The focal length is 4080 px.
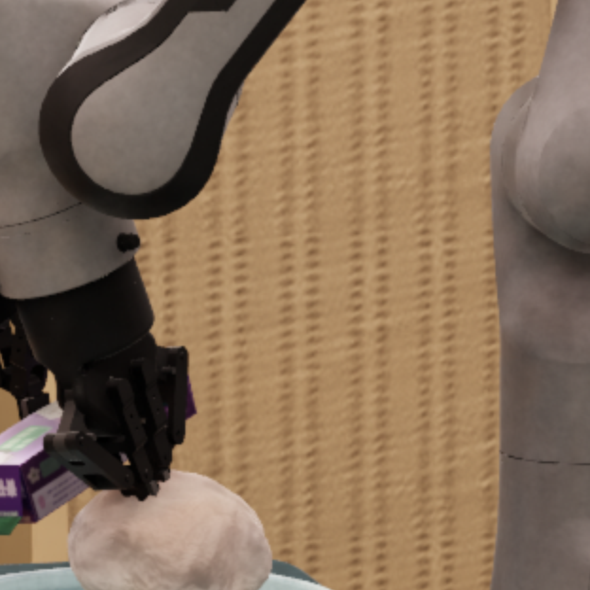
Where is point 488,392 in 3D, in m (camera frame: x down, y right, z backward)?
(0.086, 0.170, -3.597)

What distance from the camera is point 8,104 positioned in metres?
2.306

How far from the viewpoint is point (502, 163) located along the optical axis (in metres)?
2.669

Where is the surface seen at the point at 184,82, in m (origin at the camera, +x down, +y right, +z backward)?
(-0.115, -0.060, -2.209)

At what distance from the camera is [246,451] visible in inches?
139.29

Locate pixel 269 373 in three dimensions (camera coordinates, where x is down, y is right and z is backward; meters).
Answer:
(0.068, -0.022, -3.536)

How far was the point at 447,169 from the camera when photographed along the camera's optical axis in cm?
356.1

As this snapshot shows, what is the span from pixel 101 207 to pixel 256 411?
1.298 m

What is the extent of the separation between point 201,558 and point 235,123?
45.35 inches

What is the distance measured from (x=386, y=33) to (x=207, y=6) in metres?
1.336

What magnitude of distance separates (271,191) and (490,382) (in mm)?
267

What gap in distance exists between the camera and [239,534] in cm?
240.9

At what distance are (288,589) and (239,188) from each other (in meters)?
0.991

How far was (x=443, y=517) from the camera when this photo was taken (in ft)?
11.807

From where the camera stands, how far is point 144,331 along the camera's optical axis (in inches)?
93.53

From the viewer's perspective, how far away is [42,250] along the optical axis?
233.4 cm

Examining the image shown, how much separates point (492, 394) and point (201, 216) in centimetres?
31.3

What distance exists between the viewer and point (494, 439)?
3604 millimetres
